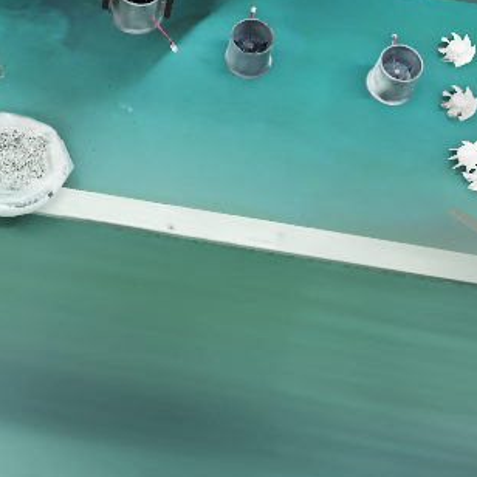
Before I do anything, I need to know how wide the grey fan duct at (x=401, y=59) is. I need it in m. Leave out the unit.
0.054
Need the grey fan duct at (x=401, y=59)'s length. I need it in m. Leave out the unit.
0.077
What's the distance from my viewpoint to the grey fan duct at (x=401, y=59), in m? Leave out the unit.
1.012
